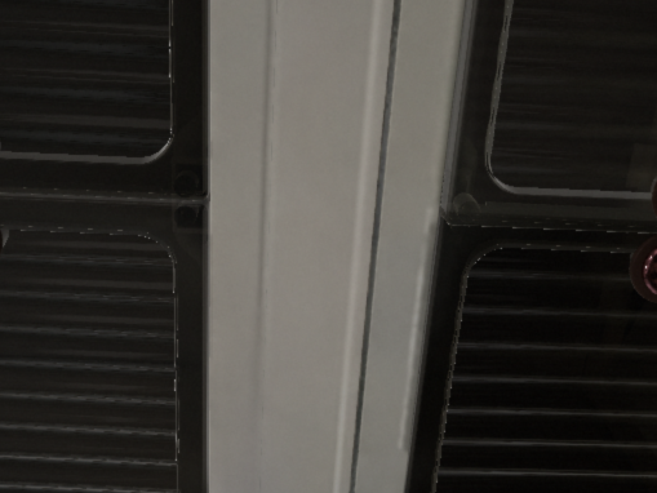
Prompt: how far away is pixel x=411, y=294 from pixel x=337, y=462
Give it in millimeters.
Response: 61

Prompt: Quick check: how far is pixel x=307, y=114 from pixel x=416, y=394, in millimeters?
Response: 89

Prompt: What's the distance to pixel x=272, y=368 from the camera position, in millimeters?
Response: 215

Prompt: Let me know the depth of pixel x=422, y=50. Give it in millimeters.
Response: 183

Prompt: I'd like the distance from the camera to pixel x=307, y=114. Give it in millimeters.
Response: 188

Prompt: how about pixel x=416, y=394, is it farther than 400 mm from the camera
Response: No

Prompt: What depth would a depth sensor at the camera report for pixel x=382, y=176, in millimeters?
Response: 196

